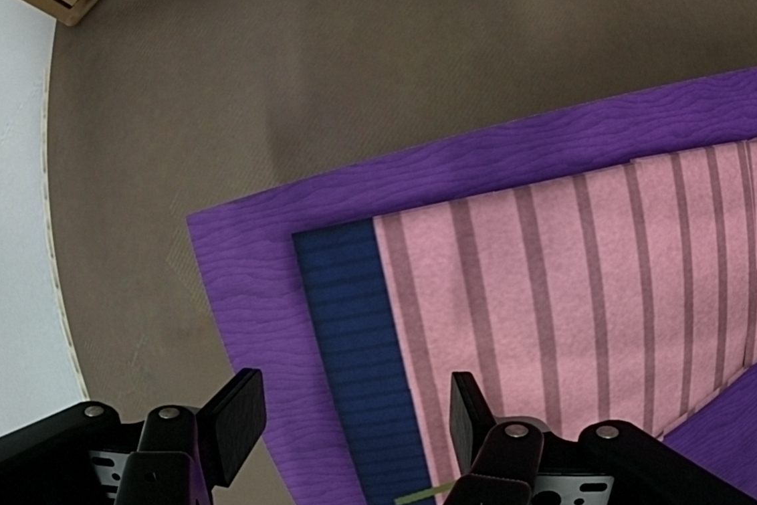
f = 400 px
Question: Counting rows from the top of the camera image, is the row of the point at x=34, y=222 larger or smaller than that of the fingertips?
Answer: The row number is smaller for the point at x=34, y=222.

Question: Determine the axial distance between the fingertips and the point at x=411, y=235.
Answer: The forward offset of the point at x=411, y=235 from the gripper's fingertips along the approach axis is 2.9 cm.

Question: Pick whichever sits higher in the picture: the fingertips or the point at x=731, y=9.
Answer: In the picture, the point at x=731, y=9 appears higher than the fingertips.

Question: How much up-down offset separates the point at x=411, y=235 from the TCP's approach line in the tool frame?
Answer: In the eye-in-hand camera, the up/down gap between the gripper's aim and the point at x=411, y=235 is 5.1 cm up.

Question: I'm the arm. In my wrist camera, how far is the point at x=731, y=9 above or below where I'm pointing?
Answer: To line the gripper up with the point at x=731, y=9 in its own frame, it must move 25.5 cm up.

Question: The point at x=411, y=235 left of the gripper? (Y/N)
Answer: N

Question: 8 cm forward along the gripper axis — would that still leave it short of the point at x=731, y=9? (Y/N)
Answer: Y

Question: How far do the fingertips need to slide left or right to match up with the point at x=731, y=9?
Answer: Centering the tool tip on the point at x=731, y=9 calls for a sideways translation of 34.2 cm right.

